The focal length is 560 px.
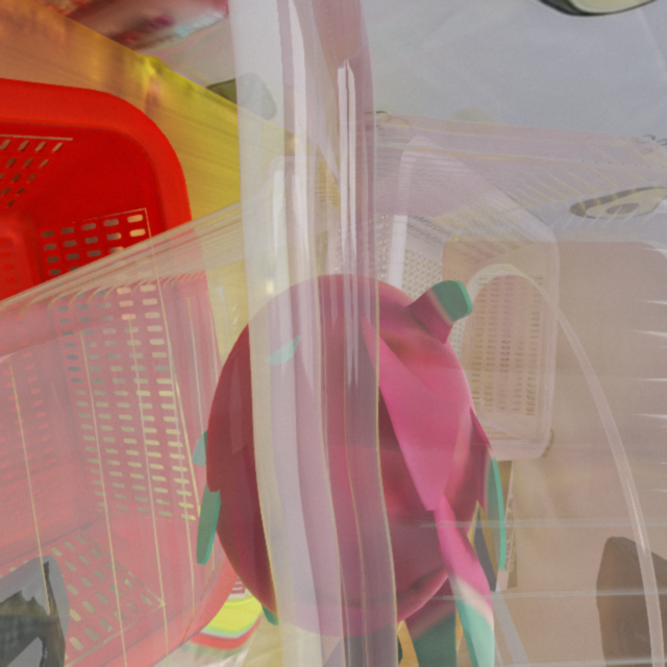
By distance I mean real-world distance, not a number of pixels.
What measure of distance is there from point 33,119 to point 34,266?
110 mm

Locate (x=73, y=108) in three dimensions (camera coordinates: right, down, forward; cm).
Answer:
(-10.6, -9.2, 22.8)

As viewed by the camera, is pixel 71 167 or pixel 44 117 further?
pixel 71 167

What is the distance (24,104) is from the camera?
0.214 meters

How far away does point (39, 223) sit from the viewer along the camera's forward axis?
0.300 meters

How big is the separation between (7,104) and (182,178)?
0.078 metres

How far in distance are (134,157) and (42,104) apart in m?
0.046

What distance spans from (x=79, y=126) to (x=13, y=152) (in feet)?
0.100

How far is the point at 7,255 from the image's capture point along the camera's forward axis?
30.5cm

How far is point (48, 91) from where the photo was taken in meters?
0.221

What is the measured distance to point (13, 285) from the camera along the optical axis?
0.299m

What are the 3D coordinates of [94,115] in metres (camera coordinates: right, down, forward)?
(-0.100, -0.092, 0.235)

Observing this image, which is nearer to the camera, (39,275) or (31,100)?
(31,100)

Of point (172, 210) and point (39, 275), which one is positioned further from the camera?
point (39, 275)

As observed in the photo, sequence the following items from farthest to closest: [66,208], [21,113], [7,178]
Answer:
1. [66,208]
2. [7,178]
3. [21,113]

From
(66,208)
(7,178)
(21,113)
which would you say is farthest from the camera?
(66,208)

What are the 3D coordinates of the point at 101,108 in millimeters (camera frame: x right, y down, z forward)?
(-98, -95, 237)

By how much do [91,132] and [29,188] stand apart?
0.056m

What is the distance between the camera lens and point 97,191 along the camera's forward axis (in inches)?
10.85

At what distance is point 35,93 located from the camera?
21.7cm

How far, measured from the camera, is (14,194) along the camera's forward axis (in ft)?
0.899

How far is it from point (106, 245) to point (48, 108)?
7.5 cm

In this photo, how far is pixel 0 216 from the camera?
0.958 ft
